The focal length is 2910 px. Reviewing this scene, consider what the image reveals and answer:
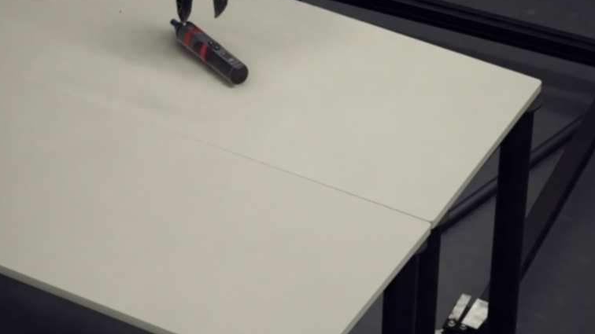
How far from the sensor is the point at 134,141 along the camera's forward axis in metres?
4.36

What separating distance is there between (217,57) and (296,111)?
15.7 centimetres

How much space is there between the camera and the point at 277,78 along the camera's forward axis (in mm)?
4494

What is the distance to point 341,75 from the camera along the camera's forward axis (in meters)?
4.50

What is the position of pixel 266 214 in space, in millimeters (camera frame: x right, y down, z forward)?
(-45, 69, 4234)

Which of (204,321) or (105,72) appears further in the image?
(105,72)

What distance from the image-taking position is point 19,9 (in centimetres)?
462.8

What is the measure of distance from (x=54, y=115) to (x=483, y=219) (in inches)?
50.17

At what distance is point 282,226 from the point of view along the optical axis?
4.21 meters

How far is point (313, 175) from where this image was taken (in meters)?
4.31

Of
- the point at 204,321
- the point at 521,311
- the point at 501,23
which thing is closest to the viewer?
the point at 204,321

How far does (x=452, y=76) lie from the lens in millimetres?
4505

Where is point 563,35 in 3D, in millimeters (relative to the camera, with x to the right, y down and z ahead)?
(520, -257, 5699)

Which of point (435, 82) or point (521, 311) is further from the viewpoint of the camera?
point (521, 311)

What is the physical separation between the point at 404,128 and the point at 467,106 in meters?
0.11

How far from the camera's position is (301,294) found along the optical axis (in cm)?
409.5

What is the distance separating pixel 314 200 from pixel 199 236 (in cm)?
18.8
